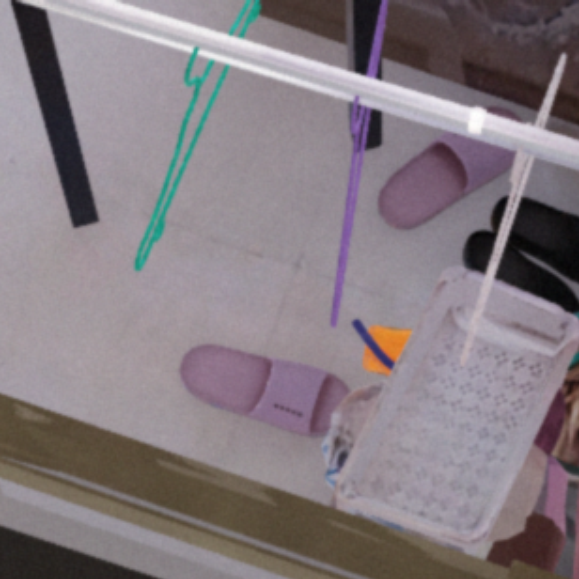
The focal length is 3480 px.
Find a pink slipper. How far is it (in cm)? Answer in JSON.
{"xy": [237, 380], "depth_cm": 535.2}
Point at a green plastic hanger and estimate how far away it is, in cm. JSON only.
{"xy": [160, 224], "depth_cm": 408.0}
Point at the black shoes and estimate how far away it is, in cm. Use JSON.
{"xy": [540, 239], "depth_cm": 539.9}
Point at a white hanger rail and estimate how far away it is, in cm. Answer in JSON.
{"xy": [224, 46], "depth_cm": 383.9}
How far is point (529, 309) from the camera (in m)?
4.342
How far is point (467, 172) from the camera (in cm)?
539.3
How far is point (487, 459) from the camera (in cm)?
430.3
